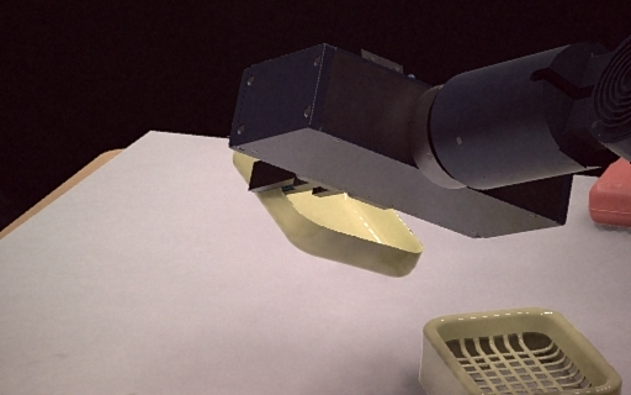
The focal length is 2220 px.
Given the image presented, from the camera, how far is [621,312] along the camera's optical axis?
1367 millimetres

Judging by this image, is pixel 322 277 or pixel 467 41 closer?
pixel 322 277

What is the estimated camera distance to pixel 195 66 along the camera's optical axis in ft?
8.986

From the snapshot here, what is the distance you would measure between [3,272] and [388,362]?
287 mm

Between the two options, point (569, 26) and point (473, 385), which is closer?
point (473, 385)

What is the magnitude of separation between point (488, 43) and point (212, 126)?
37.1cm

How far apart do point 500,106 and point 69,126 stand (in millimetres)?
1885

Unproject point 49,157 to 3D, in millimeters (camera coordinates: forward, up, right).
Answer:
(2866, 52, -342)

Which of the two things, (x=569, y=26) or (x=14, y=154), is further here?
(x=14, y=154)

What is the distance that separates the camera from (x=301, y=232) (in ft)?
3.880

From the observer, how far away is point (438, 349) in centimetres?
123.3

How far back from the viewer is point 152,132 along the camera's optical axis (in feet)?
5.634

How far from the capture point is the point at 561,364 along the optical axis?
4.240 feet

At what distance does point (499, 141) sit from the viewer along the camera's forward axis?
1.015 m

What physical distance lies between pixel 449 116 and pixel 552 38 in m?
1.553

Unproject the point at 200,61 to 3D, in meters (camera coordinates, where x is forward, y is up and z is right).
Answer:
(2.731, 0.167, -0.141)

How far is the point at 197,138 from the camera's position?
67.01 inches
